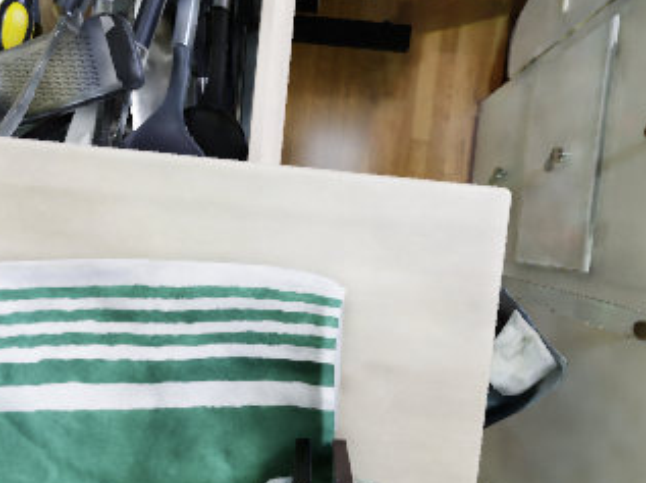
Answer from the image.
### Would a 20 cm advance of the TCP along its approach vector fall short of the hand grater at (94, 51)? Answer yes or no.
no

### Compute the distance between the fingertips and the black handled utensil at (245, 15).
37.1 cm

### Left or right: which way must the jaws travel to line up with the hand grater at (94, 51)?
left

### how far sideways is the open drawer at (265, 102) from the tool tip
4.0 cm left

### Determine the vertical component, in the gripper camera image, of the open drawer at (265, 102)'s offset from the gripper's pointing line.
21.8 cm up

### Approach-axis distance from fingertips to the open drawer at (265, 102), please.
7.7 cm

